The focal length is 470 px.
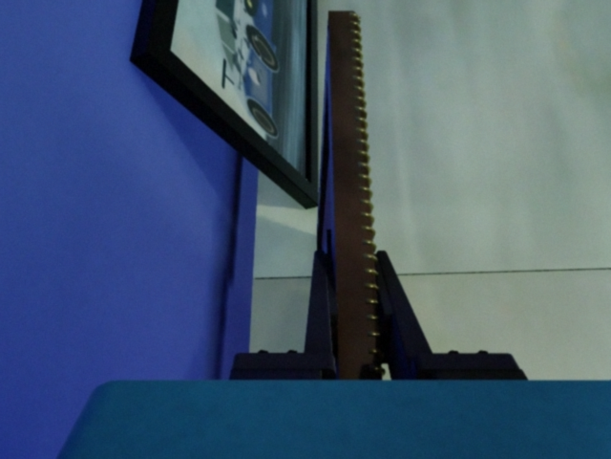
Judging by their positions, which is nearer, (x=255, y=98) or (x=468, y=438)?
(x=468, y=438)

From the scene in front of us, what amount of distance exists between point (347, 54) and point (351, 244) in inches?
3.68

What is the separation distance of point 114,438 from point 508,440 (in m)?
0.081

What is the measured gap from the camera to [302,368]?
0.121 metres

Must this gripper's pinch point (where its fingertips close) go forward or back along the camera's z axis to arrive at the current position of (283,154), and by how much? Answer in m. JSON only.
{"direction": "forward", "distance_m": 0.243}

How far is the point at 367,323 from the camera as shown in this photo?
0.159 meters

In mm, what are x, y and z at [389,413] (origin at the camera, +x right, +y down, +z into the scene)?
(18, 40, 102)

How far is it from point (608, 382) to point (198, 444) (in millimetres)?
95

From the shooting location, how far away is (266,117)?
1.396 ft

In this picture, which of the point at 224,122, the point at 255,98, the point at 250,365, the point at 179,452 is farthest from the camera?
the point at 255,98

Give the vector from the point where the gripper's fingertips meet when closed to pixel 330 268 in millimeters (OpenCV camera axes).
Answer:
(-9, -5, -16)

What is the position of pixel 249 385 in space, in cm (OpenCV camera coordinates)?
(-1.3, 3.6, 11.0)

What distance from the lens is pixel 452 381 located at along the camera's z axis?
11.1 centimetres

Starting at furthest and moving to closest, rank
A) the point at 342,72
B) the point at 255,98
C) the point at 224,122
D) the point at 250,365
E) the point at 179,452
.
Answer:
the point at 255,98 → the point at 224,122 → the point at 342,72 → the point at 250,365 → the point at 179,452

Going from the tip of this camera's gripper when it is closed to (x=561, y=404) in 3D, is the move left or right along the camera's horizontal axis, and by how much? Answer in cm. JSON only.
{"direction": "right", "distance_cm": 3.9}

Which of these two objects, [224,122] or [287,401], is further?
[224,122]

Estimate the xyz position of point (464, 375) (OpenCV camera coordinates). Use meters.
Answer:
(0.040, 0.037, 0.119)

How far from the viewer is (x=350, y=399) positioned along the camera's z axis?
106 mm

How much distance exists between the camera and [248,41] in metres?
0.423

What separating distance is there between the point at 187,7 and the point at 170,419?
32.7 cm

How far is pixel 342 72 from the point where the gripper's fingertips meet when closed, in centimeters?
9.0

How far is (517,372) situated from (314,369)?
5.2 cm

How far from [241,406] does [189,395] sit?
0.013 meters

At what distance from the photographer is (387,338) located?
0.524 feet

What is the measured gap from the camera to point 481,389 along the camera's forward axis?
10.9 centimetres

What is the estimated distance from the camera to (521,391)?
4.25 inches

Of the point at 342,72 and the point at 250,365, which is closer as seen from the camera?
the point at 250,365
